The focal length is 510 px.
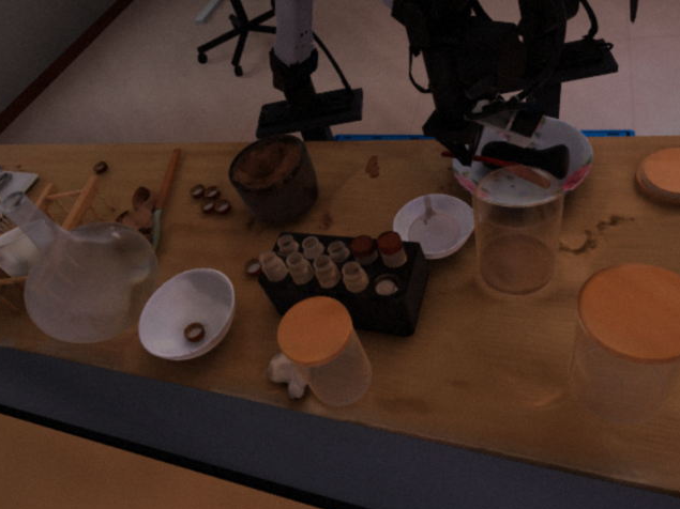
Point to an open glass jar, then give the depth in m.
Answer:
[526, 215], 0.686 m

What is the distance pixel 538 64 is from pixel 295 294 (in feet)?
2.046

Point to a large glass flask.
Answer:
[111, 276]

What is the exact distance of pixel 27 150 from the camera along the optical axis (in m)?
1.286

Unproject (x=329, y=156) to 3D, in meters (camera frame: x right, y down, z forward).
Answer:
(-0.021, -0.185, 0.958)

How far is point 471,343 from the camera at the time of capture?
2.146 feet

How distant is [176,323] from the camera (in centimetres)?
78.1

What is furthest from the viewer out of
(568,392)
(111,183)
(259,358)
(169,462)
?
(169,462)

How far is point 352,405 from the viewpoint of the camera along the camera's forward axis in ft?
2.109

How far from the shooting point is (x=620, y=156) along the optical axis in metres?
0.780

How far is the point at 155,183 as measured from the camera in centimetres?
104.8

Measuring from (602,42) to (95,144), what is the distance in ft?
3.659

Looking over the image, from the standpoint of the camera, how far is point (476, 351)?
0.647 m

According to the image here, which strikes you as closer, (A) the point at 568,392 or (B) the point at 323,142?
(A) the point at 568,392

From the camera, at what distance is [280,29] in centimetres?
86.0

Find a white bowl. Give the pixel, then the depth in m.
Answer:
(164, 337), 0.758 m

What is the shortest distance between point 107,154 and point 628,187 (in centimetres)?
105.7

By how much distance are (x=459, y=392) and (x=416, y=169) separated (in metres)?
0.405

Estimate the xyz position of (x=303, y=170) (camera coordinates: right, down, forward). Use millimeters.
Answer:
(-59, -136, 820)

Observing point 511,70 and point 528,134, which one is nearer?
point 511,70
